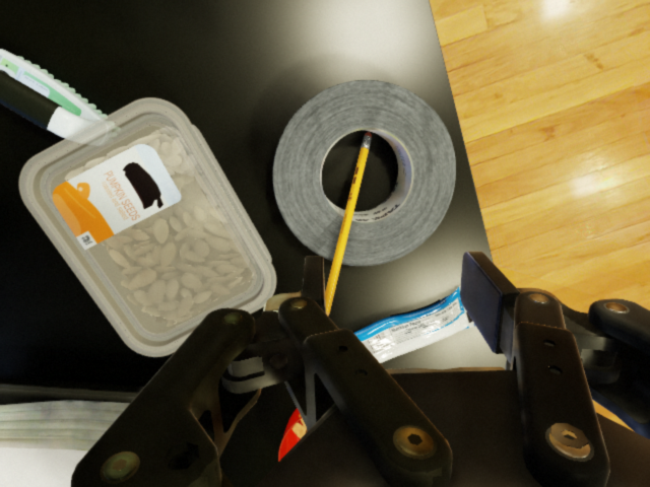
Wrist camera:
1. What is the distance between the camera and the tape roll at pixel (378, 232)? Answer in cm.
Looks like 36.2 centimeters.
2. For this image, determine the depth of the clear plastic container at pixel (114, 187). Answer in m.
The depth is 0.320 meters.
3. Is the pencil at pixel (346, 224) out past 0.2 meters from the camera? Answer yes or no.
yes
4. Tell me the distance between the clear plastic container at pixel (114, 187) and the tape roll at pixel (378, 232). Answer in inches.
Close to 8.5 inches.
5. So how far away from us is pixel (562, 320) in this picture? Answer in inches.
Pixel (562, 320) sits about 4.3 inches away.
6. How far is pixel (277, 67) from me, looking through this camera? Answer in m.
0.369 meters from the camera.
